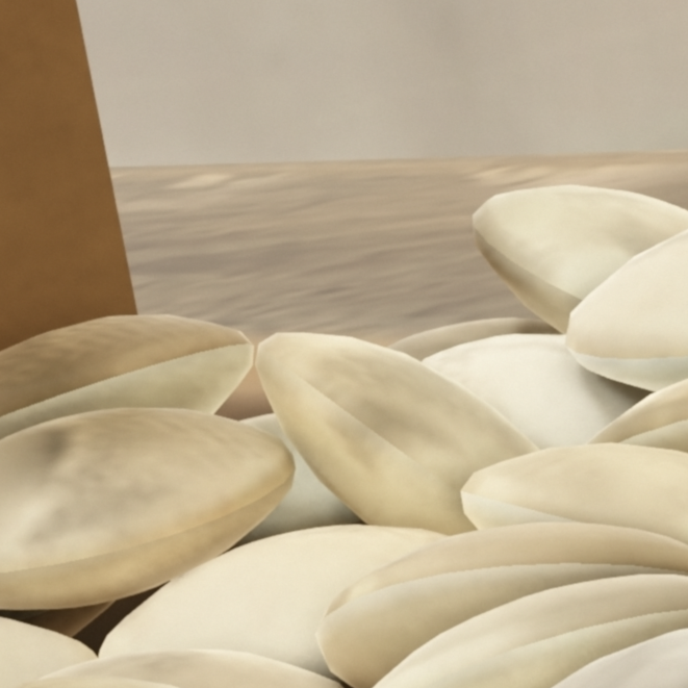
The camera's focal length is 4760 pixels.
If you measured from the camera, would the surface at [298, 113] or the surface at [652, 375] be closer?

The surface at [652, 375].

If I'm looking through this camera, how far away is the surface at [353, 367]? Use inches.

Approx. 19.9 inches.

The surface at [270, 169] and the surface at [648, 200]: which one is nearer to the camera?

The surface at [648, 200].

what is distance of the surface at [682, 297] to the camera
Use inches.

Approx. 20.7 inches.

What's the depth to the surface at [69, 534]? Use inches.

Approx. 19.3 inches.

